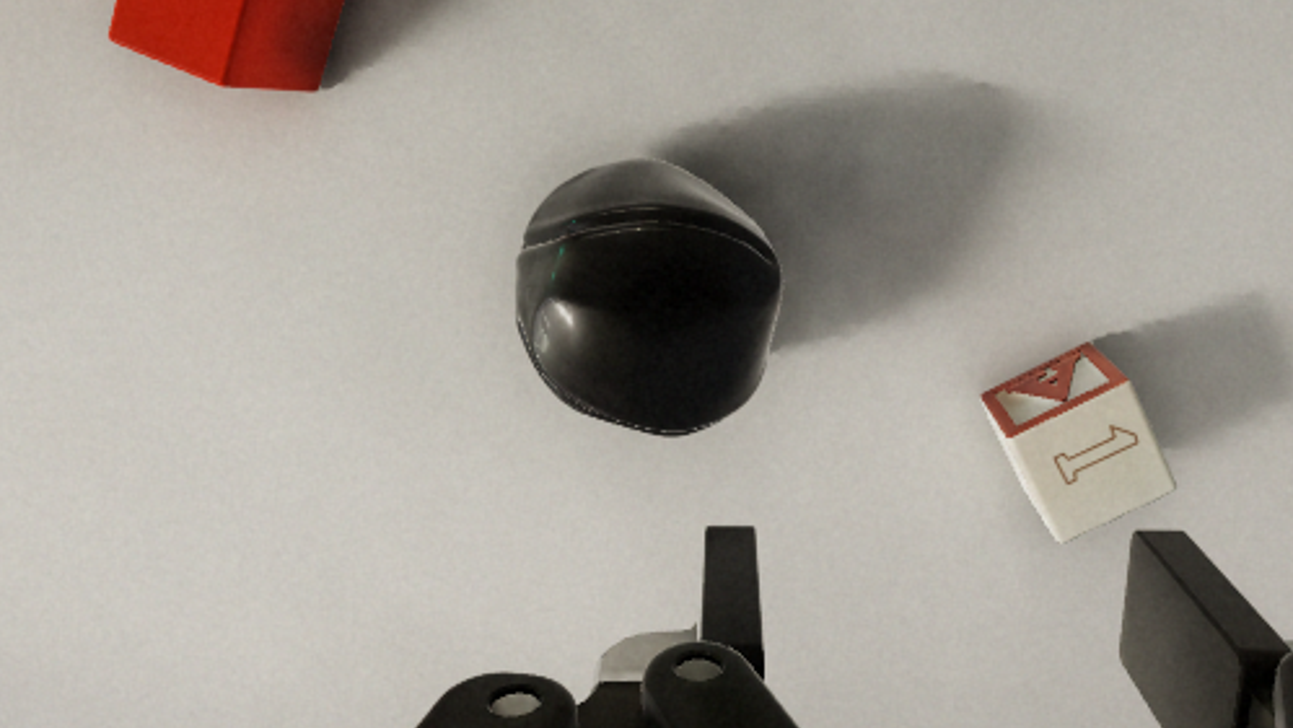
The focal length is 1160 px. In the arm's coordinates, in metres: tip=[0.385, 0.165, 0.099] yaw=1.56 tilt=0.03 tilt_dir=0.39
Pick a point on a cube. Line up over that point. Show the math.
Cube: pixel (1115, 452)
Going straight down, the gripper lands at: (848, 347)
Gap right in the image ≈ 0.057 m
Gap up in the image ≈ -0.014 m
Image right, in the arm's axes = (cos(yaw), sin(yaw)) = (cos(1.56), sin(1.56)) = (0.011, 1.000)
Image up, in the arm's axes = (-sin(yaw), cos(yaw)) = (-1.000, 0.011)
Move = gap right * image right + gap up * image up = 0.057 * (0.011, 1.000) + (-0.014) * (-1.000, 0.011) = (0.015, 0.057) m
Goal = tip + move = (0.385, 0.165) + (0.015, 0.057) = (0.400, 0.222) m
Length of the move = sqrt(0.015^2 + 0.057^2) = 0.059 m
Lined up already (within 0.02 m)? 0.059 >= 0.02, so no
